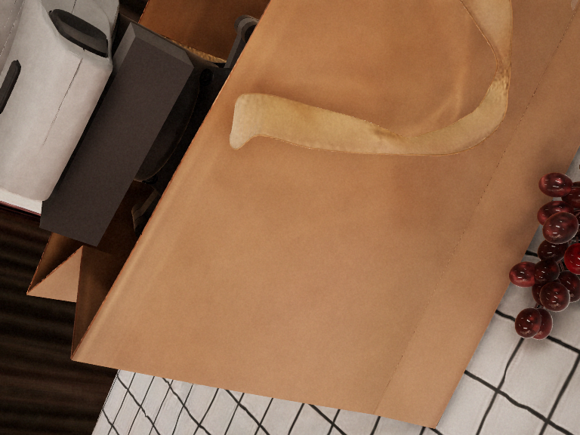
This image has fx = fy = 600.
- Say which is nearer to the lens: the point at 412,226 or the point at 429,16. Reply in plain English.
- The nearer one is the point at 429,16.
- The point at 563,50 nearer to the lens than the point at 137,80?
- no
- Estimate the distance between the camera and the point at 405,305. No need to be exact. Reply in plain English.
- I'd say 39 cm.
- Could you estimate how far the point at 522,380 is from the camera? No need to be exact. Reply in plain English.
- Approximately 39 cm.
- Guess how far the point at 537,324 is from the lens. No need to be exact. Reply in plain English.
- It's roughly 37 cm from the lens.
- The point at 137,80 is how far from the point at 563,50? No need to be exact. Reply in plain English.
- Roughly 29 cm in a straight line.
